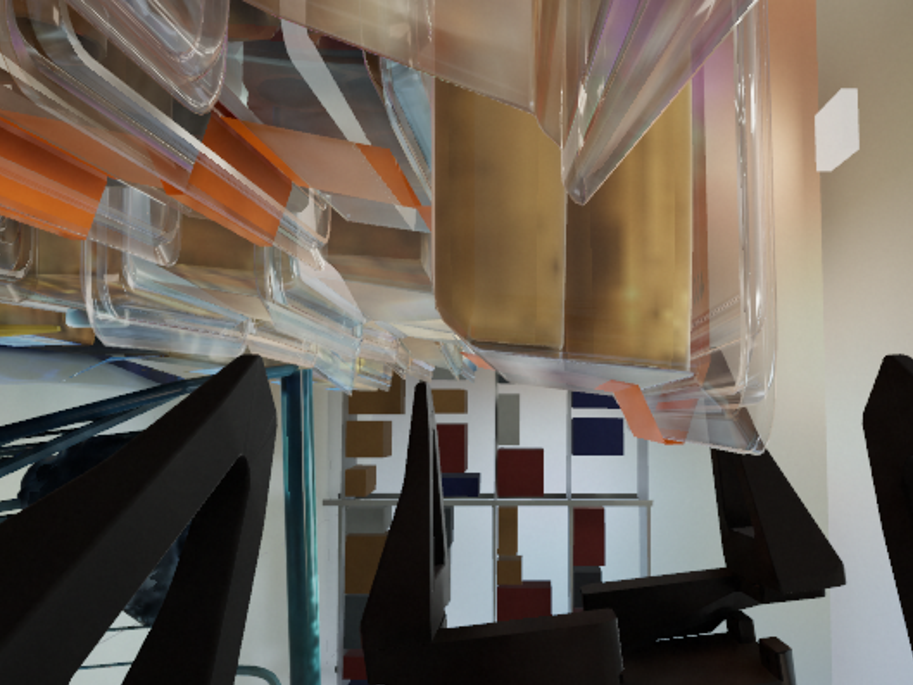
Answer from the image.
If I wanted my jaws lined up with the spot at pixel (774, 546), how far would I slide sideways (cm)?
Around 6.4cm right.

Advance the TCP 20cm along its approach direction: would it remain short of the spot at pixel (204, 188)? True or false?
false

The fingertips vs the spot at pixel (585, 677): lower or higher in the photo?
The fingertips are higher in the photo.

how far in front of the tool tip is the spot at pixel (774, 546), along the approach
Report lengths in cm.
5.3cm.

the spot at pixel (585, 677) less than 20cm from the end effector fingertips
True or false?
true

